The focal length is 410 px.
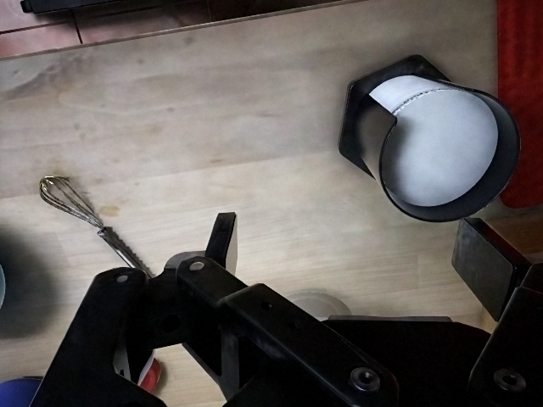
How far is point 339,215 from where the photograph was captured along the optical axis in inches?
12.07

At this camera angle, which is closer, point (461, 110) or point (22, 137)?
point (461, 110)

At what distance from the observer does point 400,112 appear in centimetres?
20.5

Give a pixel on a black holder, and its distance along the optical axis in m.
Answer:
[367,136], 0.225 m

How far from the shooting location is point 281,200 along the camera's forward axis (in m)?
0.301

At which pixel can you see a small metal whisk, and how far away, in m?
[131, 263], 0.314 m

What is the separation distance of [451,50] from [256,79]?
12.6 centimetres

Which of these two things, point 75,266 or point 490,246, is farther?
point 75,266

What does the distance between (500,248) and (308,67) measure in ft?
0.571

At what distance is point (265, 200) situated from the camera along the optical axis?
0.987 feet

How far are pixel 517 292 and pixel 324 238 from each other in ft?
0.715

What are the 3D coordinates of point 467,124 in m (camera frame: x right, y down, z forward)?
(0.101, -0.041, 0.209)

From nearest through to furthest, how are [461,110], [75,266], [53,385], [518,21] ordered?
[53,385] < [461,110] < [518,21] < [75,266]

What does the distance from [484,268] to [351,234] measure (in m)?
0.176

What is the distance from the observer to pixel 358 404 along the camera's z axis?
0.068m

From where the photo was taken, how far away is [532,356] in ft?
0.256

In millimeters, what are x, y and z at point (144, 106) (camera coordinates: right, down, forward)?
(-85, -65, 272)

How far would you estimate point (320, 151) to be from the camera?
0.286 m

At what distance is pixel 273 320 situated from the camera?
0.086 metres
